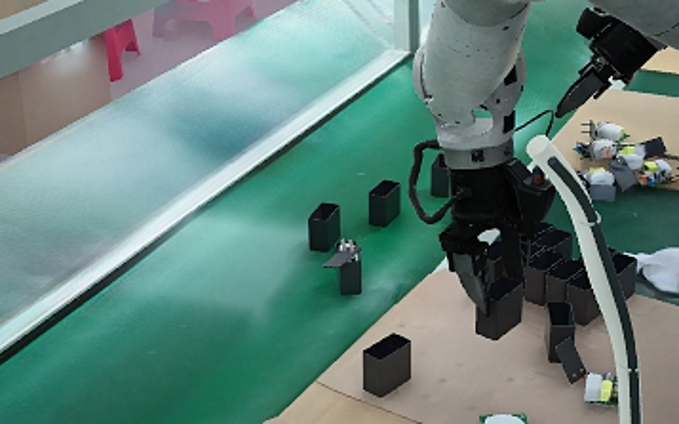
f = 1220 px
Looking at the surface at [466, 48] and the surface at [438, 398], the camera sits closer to the surface at [466, 48].
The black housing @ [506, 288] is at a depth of 1.4 metres.
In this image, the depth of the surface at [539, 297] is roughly 1.5 metres.
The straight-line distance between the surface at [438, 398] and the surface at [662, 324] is 0.3 metres.
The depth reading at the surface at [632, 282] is 1.5 metres.
